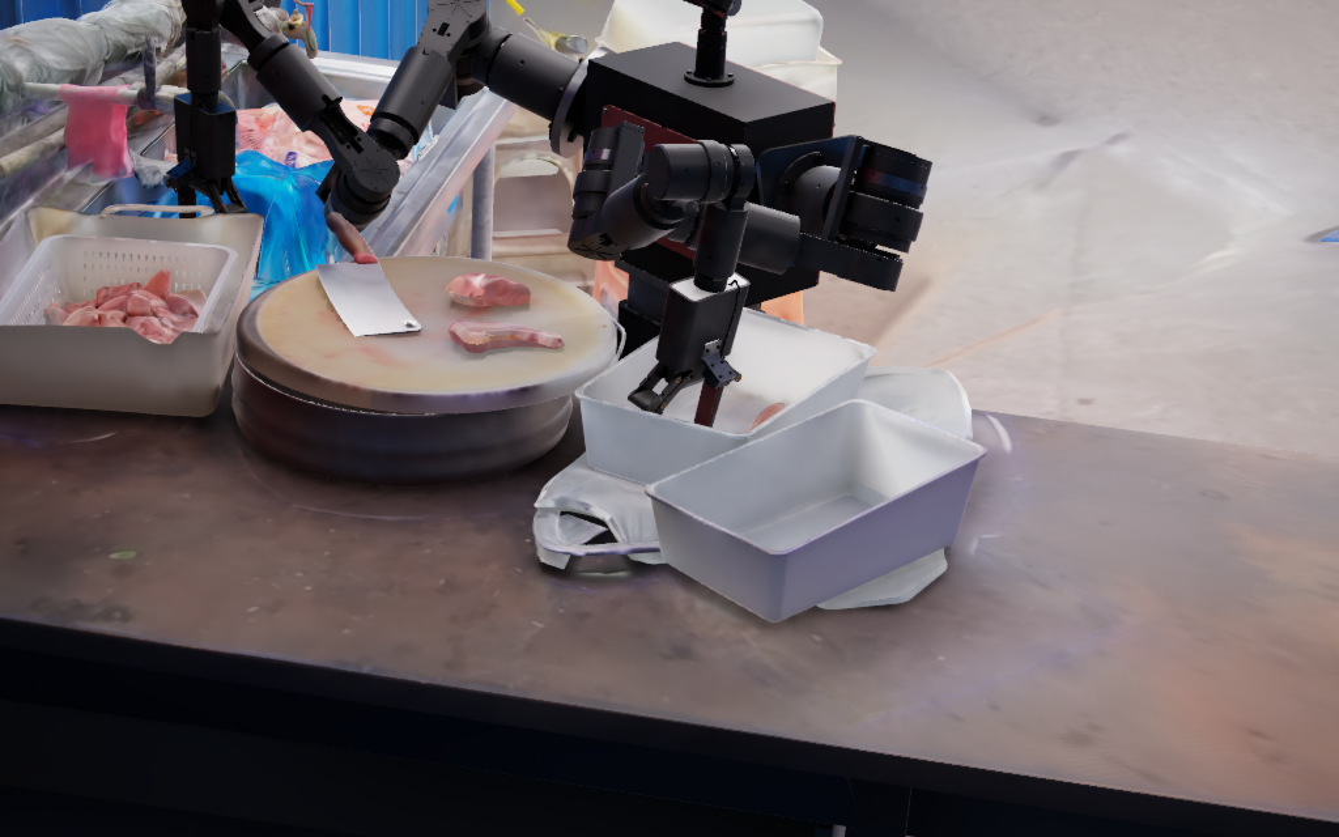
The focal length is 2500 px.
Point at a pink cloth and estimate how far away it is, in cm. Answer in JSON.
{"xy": [93, 140], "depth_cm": 357.0}
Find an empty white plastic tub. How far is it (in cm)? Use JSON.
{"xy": [789, 555], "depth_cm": 250.0}
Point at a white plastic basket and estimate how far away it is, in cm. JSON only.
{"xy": [69, 245], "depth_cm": 317.1}
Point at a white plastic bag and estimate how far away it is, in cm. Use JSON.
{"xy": [556, 549], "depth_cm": 263.8}
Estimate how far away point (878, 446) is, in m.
2.81
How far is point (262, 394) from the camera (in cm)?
282.2
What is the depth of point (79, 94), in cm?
354.8
